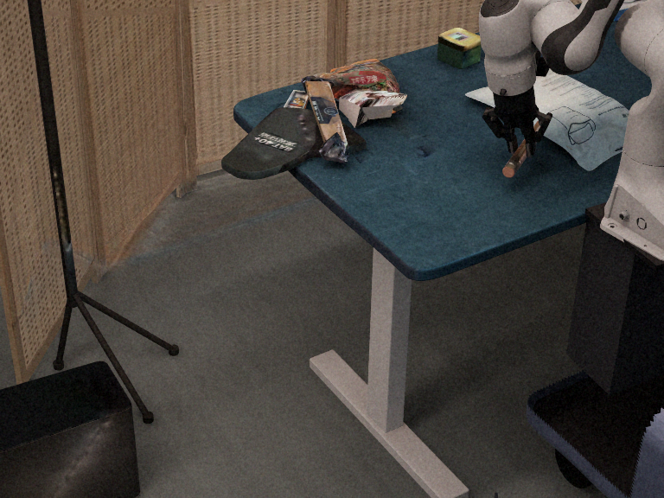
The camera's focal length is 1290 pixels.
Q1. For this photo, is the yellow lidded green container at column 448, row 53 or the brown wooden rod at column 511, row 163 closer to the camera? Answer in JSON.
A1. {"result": "brown wooden rod"}

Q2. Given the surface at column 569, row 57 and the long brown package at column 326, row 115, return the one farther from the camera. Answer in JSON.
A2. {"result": "long brown package at column 326, row 115"}

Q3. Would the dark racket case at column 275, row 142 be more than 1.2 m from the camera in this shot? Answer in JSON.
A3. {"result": true}

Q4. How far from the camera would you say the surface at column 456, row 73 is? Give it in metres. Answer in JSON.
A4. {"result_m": 2.85}

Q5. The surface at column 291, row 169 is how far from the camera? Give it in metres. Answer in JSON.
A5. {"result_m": 2.54}

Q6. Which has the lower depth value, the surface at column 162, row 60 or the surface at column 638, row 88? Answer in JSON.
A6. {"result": "surface at column 638, row 88"}

